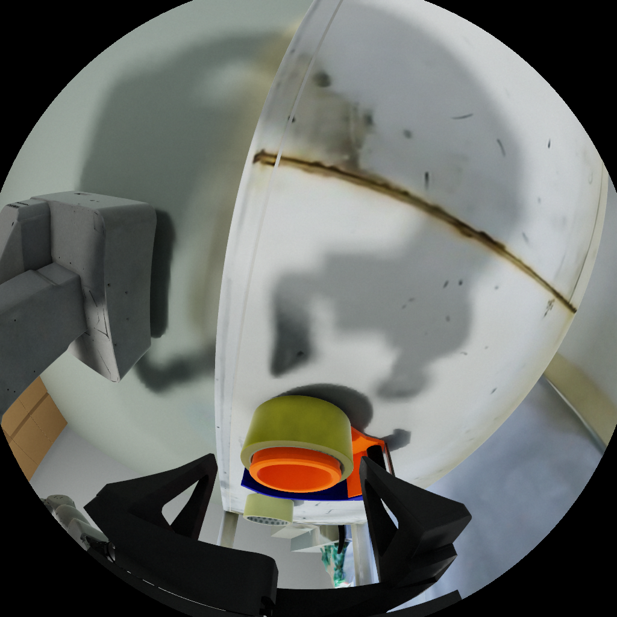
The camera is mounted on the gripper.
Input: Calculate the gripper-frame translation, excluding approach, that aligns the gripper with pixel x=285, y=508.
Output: Left by 2.5 cm; down by 26.0 cm
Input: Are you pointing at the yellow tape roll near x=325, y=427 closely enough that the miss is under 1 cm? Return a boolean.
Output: False
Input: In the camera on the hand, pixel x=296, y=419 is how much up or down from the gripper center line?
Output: Up by 1.0 cm
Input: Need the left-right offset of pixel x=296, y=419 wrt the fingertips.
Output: Right by 0.5 cm
